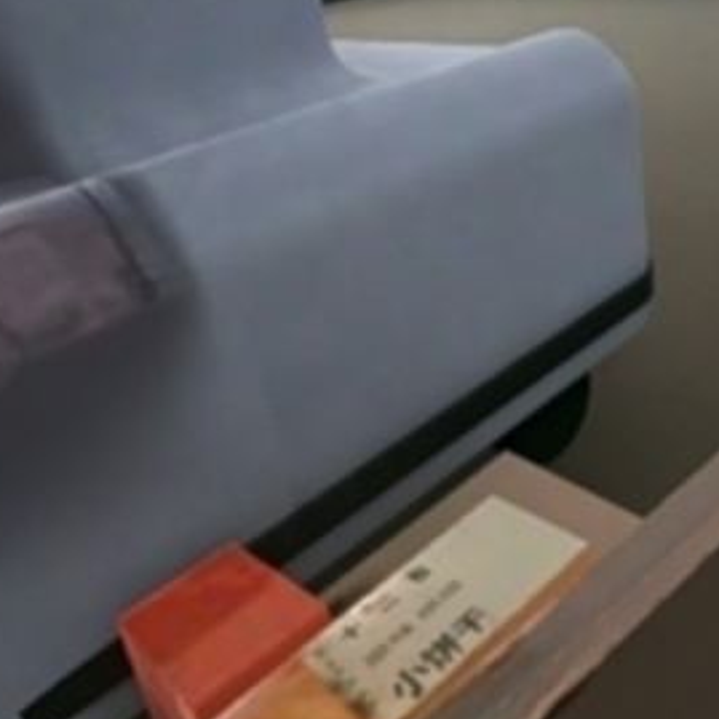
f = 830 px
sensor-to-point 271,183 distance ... 47.8 centimeters
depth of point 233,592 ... 44.7 centimeters
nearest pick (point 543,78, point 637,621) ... Point 637,621
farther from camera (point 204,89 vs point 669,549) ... Point 204,89
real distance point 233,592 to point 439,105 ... 31.6 centimeters
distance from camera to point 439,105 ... 54.0 centimeters
